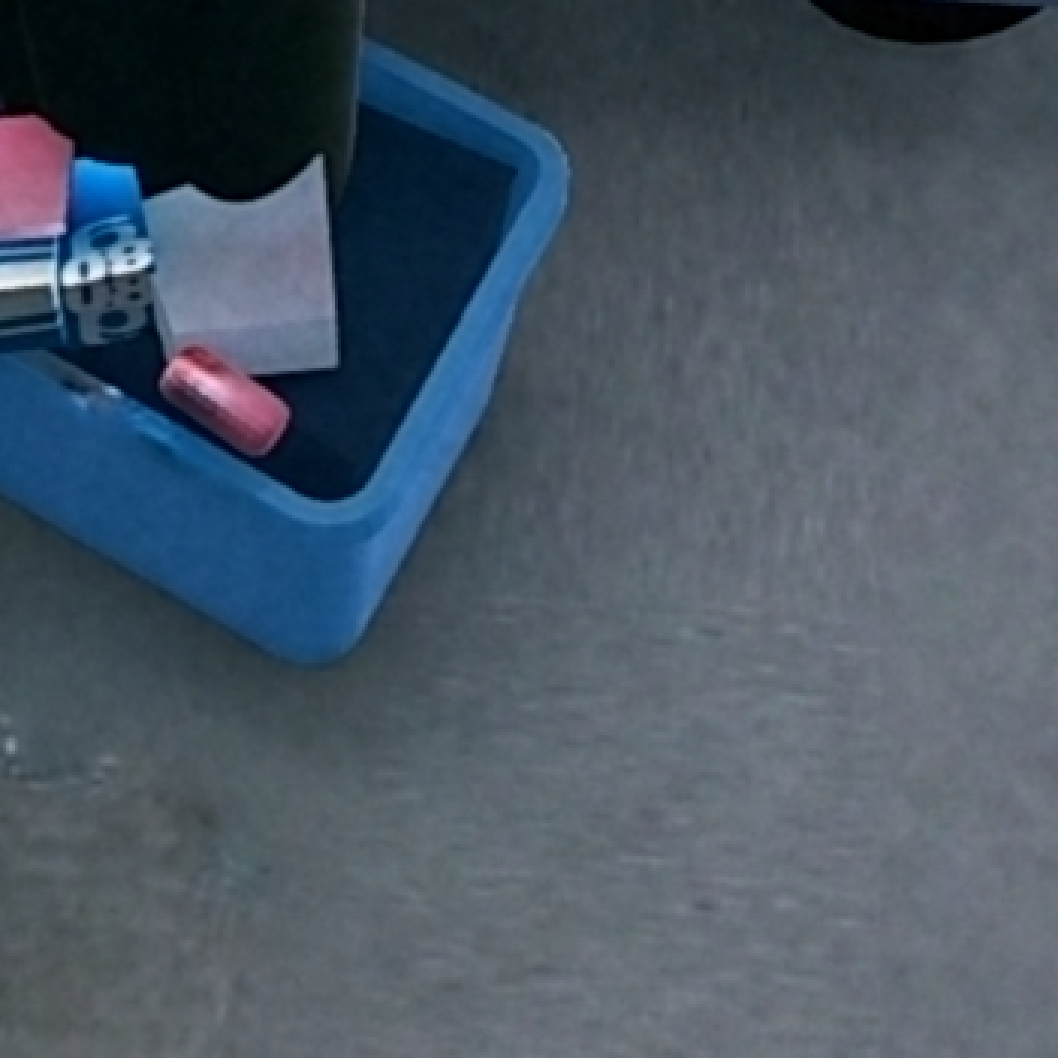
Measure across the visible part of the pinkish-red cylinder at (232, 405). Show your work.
Real size ≈ 5.9 cm
Edge pixels: (171, 363), (276, 436)
Size in the image = √((276 − 171)² + (436 − 363)²) = 128 px
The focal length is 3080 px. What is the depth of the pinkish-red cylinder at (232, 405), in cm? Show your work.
Depth = focal length × real size ÷ size in the image = 3080 × 5.9 ÷ 128 = 142.0 cm
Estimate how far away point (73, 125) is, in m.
1.460
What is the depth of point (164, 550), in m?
1.608
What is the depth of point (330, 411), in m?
1.475
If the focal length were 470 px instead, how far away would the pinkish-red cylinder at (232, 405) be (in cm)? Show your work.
Depth = focal length × real size ÷ size in the image = 470 × 5.9 ÷ 128 = 21.7 cm
